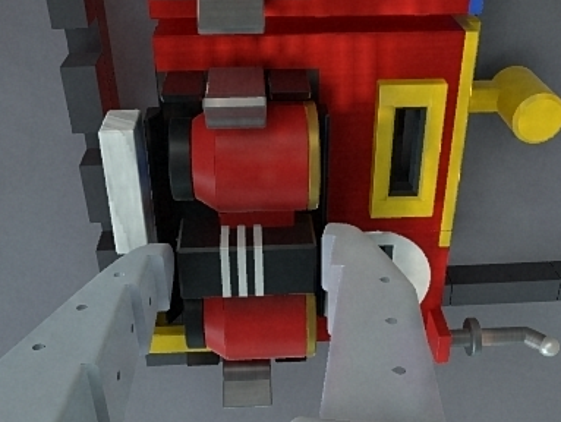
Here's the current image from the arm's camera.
Question: At what distance from the camera does the yellow drawer at pixel [526, 97] appear, in centimeters? Format: JSON
Answer: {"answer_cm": 15.3}

Question: Find the distance between the spot at [125, 12] and the camera. [centimeters] Format: JSON
Answer: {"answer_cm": 16.7}

Question: What depth would a depth sensor at the camera report for the spot at [155, 397], in centimeters? Format: JSON
Answer: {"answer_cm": 23.0}

Question: Given the spot at [280, 21] and the spot at [208, 415], return the one closer to the camera. Format: JSON
Answer: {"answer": "spot at [280, 21]"}

